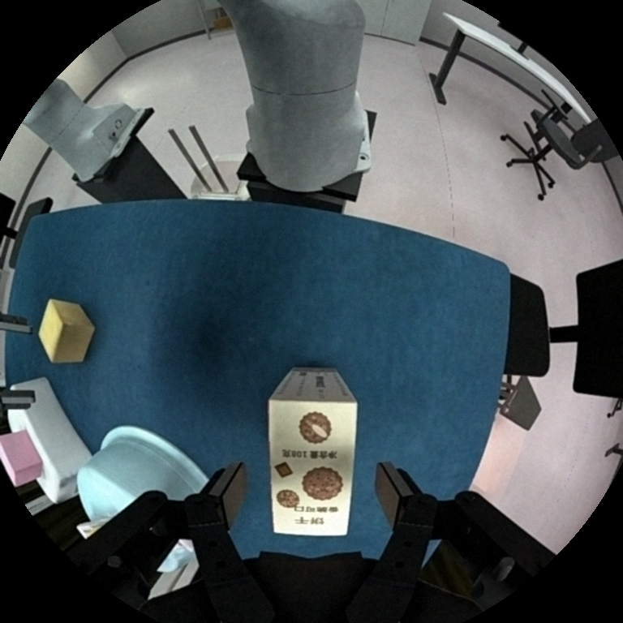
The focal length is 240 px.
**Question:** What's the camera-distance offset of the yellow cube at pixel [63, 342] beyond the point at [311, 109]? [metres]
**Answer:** Roughly 0.047 meters.

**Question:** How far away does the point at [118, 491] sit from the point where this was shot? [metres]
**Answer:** Roughly 0.151 meters.

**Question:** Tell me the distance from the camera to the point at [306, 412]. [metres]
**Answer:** Roughly 0.117 meters.

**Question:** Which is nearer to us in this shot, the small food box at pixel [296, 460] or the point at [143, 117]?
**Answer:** The small food box at pixel [296, 460].

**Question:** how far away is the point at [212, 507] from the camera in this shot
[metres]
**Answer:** Roughly 0.063 meters.

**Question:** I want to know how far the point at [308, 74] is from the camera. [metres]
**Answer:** Roughly 0.124 meters.

